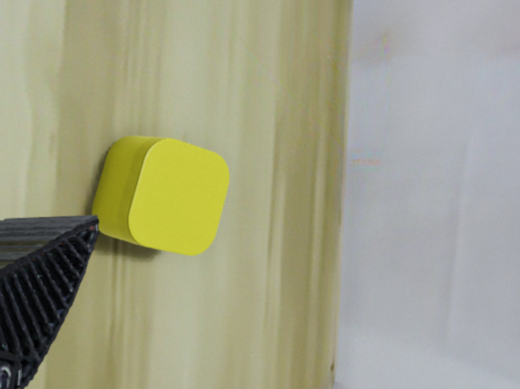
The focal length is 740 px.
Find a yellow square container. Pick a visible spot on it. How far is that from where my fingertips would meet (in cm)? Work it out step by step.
Where the fingertips would meet: pixel (56, 62), depth ≈ 19.2 cm
Yellow square container: pixel (103, 206), depth ≈ 37.5 cm
Ahead = object depth − fingertip depth = 37.5 − 19.2 = 18.3 cm
Right of the fingertips ≈ -4.0 cm
Down from the fingertips ≈ 6.1 cm
Distance = √(ahead² + right² + down²) = √(18.3² + (-4.0)² + 6.1²) = 19.7 cm
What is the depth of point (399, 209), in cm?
50.4
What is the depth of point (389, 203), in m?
0.51
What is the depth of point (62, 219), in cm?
18.1
